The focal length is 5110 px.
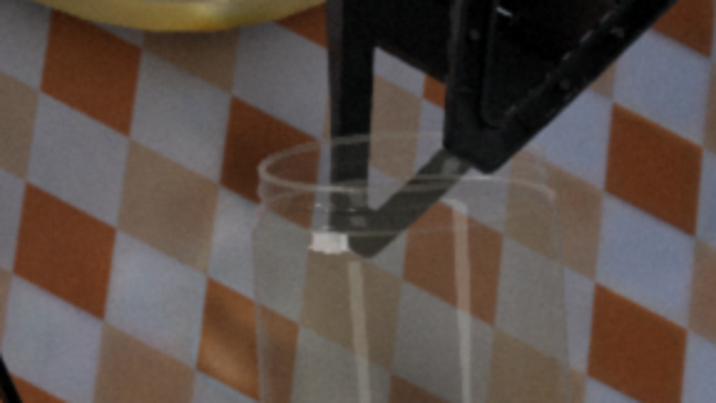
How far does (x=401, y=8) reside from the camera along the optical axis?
1388 millimetres

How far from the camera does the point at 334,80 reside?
138.3 centimetres

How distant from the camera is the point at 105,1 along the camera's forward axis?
164.2cm

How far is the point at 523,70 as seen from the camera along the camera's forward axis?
1395 millimetres

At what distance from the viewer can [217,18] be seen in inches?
65.00

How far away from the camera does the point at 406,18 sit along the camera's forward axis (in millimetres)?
1388

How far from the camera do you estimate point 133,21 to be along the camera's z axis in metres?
1.651

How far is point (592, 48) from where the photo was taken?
128.8cm

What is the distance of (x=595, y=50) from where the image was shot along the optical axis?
50.73 inches
